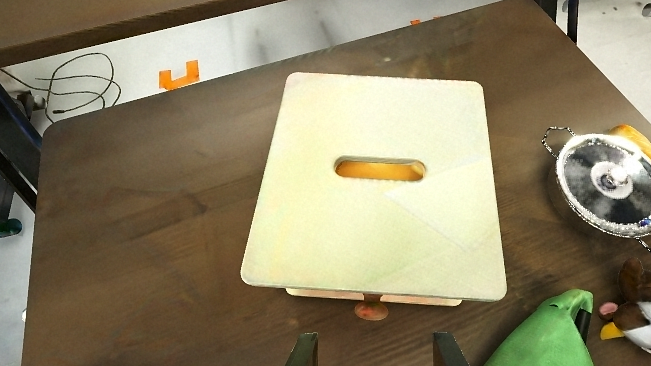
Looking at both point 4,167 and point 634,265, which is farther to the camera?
point 4,167

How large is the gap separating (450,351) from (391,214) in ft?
0.287

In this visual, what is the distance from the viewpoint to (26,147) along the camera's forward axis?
0.386 meters

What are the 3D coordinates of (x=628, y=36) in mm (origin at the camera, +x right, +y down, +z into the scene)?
(1362, -655, 1180)

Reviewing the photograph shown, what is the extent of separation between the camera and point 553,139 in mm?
309

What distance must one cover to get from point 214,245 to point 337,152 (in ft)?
0.549

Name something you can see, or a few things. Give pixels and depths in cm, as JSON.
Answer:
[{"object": "silver pot lid", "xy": [627, 195], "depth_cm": 24.7}, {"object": "wooden box", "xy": [381, 123], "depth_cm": 21.6}, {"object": "silver metal pot", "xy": [586, 225], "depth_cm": 25.7}]

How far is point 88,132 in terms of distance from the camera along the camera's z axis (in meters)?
0.387

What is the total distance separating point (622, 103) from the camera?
12.35 inches

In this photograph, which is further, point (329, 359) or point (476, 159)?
point (329, 359)

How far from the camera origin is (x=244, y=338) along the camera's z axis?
28.4 cm

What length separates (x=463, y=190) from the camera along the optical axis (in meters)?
0.190

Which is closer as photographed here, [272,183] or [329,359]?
[272,183]

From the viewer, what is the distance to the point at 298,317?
0.284 metres

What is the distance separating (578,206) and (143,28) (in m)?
0.391

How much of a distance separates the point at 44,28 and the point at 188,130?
13.7 cm

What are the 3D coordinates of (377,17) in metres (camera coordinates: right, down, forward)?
(0.247, -0.760, 1.374)

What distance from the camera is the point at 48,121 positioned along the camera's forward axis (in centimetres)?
132.5
